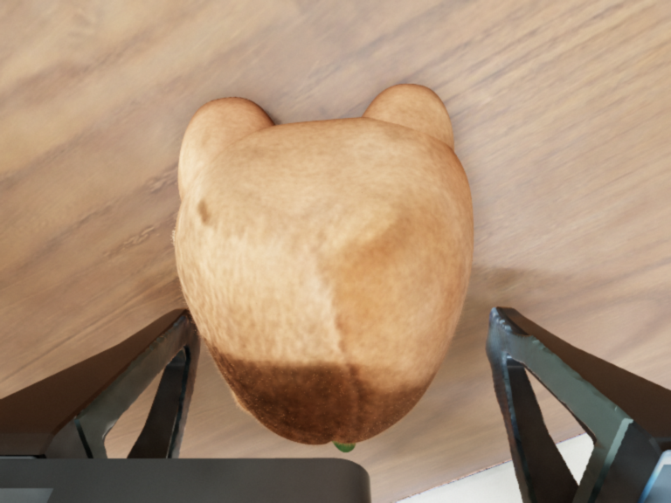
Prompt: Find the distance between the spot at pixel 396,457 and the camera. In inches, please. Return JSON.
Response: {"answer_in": 13.0}

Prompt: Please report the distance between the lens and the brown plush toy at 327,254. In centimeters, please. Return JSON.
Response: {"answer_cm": 11.4}

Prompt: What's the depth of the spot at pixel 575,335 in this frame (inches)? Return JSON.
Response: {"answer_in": 10.2}

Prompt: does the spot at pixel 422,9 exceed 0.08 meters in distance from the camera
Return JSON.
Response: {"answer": true}

